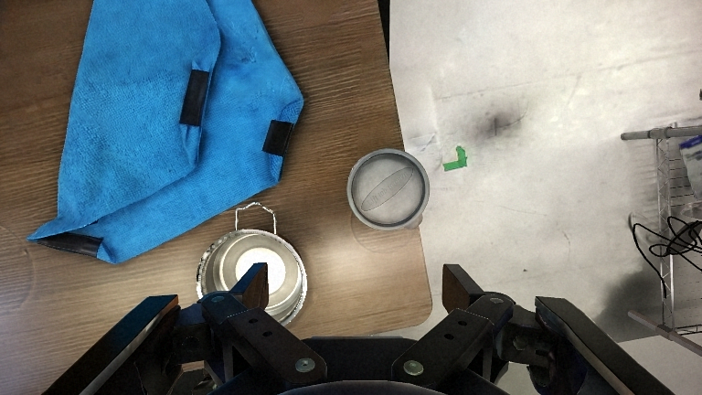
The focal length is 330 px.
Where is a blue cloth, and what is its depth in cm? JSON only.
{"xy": [155, 68], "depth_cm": 29.7}
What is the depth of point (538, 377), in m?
0.11
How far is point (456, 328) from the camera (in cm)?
9.3
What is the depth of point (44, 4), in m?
0.29
